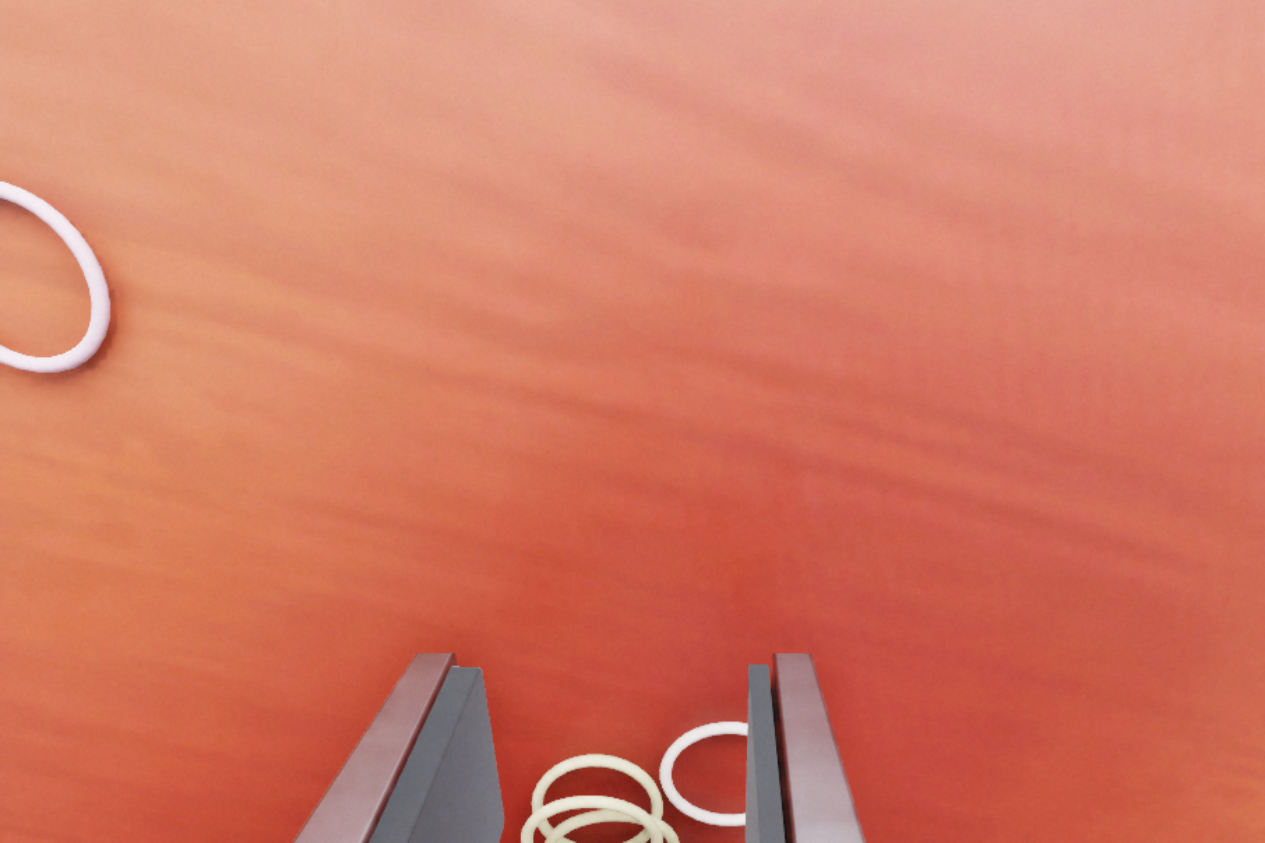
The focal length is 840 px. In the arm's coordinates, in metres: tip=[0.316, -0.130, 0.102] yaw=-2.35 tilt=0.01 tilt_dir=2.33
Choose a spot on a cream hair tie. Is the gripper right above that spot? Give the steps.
Cream hair tie: at (541, 817)
Where the gripper would land: (637, 621)
Error right in the image ≈ -0.014 m
Error up in the image ≈ -0.027 m
Image right, in the arm's axes = (cos(yaw), sin(yaw)) = (cos(-2.35), sin(-2.35)) = (-0.703, -0.711)
Image up, in the arm's axes = (-sin(yaw), cos(yaw)) = (0.711, -0.703)
Move = error right × image right + error up × image up = -0.014 × (-0.703, -0.711) + (-0.027) × (0.711, -0.703) = (-0.009, 0.029) m
New position = tip + move = (0.316, -0.130) + (-0.009, 0.029) = (0.307, -0.101) m
Distance to move = √((-0.009)² + 0.029²) = 0.030 m
Lined up (within 0.02 m)? 0.030 ≥ 0.02, so no
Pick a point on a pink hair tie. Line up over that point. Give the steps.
Pink hair tie: at (102, 316)
Where the gripper would land: (637, 621)
Error right in the image ≈ -0.057 m
Error up in the image ≈ 0.042 m
Image right, in the arm's axes = (cos(yaw), sin(yaw)) = (cos(-2.35), sin(-2.35)) = (-0.703, -0.711)
Image up, in the arm's axes = (-sin(yaw), cos(yaw)) = (0.711, -0.703)
Move = error right × image right + error up × image up = -0.057 × (-0.703, -0.711) + 0.042 × (0.711, -0.703) = (0.070, 0.011) m
New position = tip + move = (0.316, -0.130) + (0.070, 0.011) = (0.386, -0.119) m
Distance to move = √(0.070² + 0.011²) = 0.071 m
Lined up before moving (within 0.02 m)? 0.071 ≥ 0.02, so no
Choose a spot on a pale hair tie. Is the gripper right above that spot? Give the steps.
Pale hair tie: at (721, 821)
Where the gripper would land: (637, 621)
Error right in the image ≈ 0.012 m
Error up in the image ≈ -0.035 m
Image right, in the arm's axes = (cos(yaw), sin(yaw)) = (cos(-2.35), sin(-2.35)) = (-0.703, -0.711)
Image up, in the arm's axes = (-sin(yaw), cos(yaw)) = (0.711, -0.703)
Move = error right × image right + error up × image up = 0.012 × (-0.703, -0.711) + (-0.035) × (0.711, -0.703) = (-0.033, 0.016) m
New position = tip + move = (0.316, -0.130) + (-0.033, 0.016) = (0.283, -0.114) m
Distance to move = √((-0.033)² + 0.016²) = 0.037 m
Lined up (within 0.02 m)? 0.037 ≥ 0.02, so no
